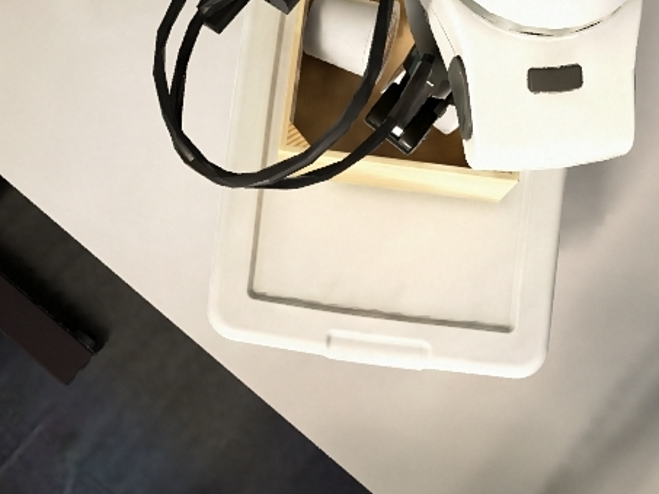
The vector from the rectangular plastic lid at (416,282) to the point at (627,41) has a length of 0.26 m.
Measured from the camera, the closer of the point at (626,83) and the rectangular plastic lid at (416,282) is the point at (626,83).
Seen from the camera, the point at (461,35) lies at a depth of 0.40 m.
The range from the camera to the point at (120,279) is 1.82 m.
The image puts the point at (328,67) at a depth of 0.66 m.
Of the point at (34,340) and the point at (578,186), the one with the larger depth is the point at (34,340).
From the viewpoint of this photo, the point at (627,41) is 0.40 m away.
